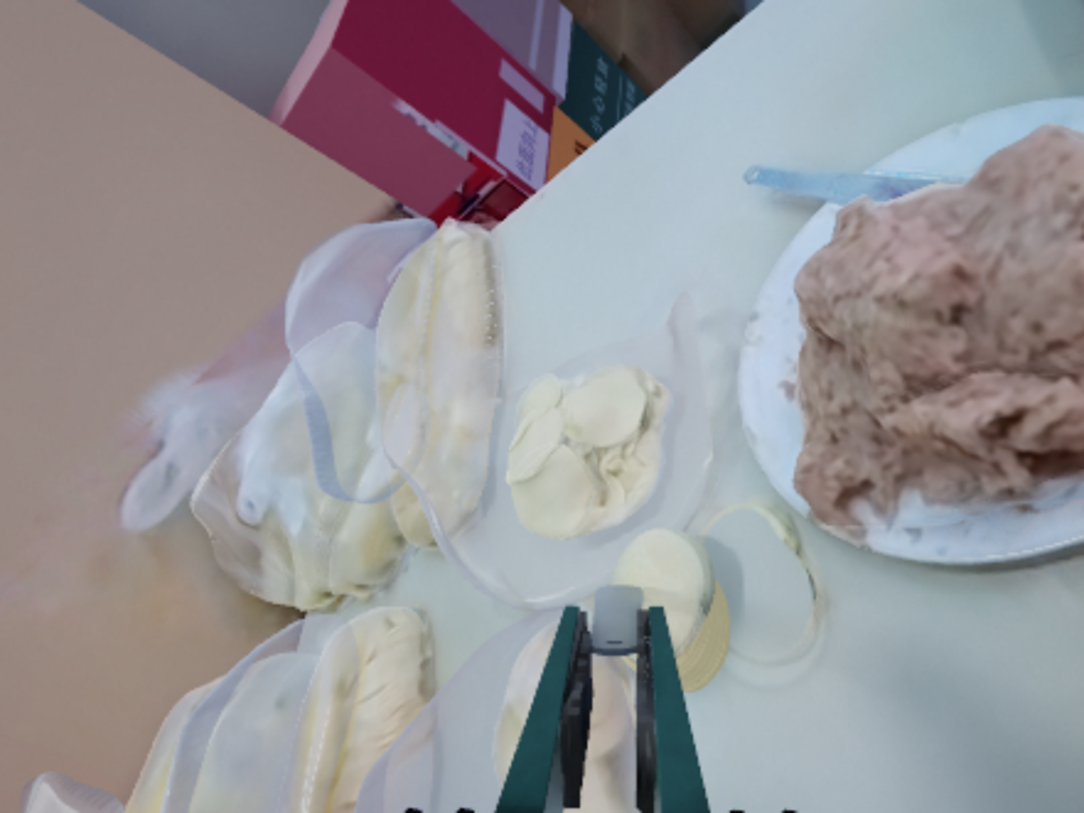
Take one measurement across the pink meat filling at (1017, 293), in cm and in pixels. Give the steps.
True size ≈ 12.7 cm
Edge pixels: (980, 167), (1074, 483)
Size in pixels = √((1074 - 980)² + (483 - 167)²) = 330 px
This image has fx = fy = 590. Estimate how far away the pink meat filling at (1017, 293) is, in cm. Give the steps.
Distance = focal length · true size / size in pixels = 590 · 12.7 / 330 = 22.7 cm
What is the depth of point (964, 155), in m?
0.31
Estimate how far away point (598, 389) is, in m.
0.41
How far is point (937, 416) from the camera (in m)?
0.23
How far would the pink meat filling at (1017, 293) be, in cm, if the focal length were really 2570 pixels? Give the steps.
Distance = focal length · true size / size in pixels = 2570 · 12.7 / 330 = 98.9 cm
